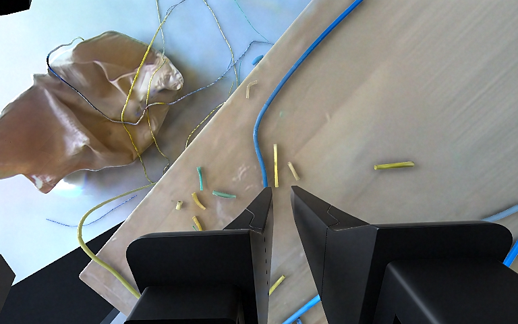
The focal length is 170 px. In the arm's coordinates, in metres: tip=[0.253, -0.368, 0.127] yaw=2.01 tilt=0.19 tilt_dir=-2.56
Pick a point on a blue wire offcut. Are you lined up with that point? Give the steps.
Blue wire offcut: pixel (302, 310)
Where the gripper would land: (277, 179)
Error right in the picture ≈ 0.017 m
Error up in the picture ≈ -0.123 m
Picture right, in the arm's axes = (cos(yaw), sin(yaw)) = (cos(2.01), sin(2.01)) = (-0.425, 0.905)
Picture up, in the arm's axes = (-sin(yaw), cos(yaw)) = (-0.905, -0.425)
Move = error right × picture right + error up × picture up = 0.017 × (-0.425, 0.905) + (-0.123) × (-0.905, -0.425) = (0.104, 0.068) m
Target = tip + move = (0.253, -0.368) + (0.104, 0.068) = (0.357, -0.300) m
Distance to move = √(0.104² + 0.068²) = 0.124 m
Lined up (within 0.02 m)? 0.124 ≥ 0.02, so no
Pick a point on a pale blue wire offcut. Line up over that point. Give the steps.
Pale blue wire offcut: pixel (506, 212)
Where the gripper would land: (277, 179)
Error right in the picture ≈ 0.180 m
Error up in the picture ≈ -0.033 m
Picture right, in the arm's axes = (cos(yaw), sin(yaw)) = (cos(2.01), sin(2.01)) = (-0.425, 0.905)
Picture up, in the arm's axes = (-sin(yaw), cos(yaw)) = (-0.905, -0.425)
Move = error right × picture right + error up × picture up = 0.180 × (-0.425, 0.905) + (-0.033) × (-0.905, -0.425) = (-0.047, 0.177) m
Target = tip + move = (0.253, -0.368) + (-0.047, 0.177) = (0.206, -0.191) m
Distance to move = √((-0.047)² + 0.177²) = 0.183 m
Already lined up (within 0.02 m)? 0.183 ≥ 0.02, so no
